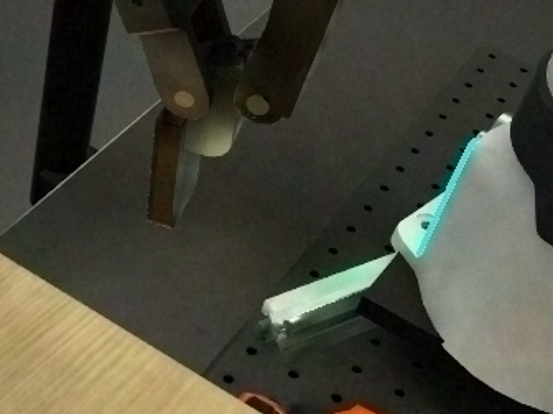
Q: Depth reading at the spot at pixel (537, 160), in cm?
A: 54.6 cm
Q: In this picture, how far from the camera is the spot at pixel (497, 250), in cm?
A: 58.0 cm
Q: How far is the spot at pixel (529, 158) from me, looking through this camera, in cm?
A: 55.1 cm
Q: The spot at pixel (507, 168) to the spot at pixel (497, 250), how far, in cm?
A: 3.9 cm
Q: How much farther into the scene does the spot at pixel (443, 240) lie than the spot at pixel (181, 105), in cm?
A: 33.5 cm
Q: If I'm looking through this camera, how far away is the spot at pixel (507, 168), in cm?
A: 57.6 cm
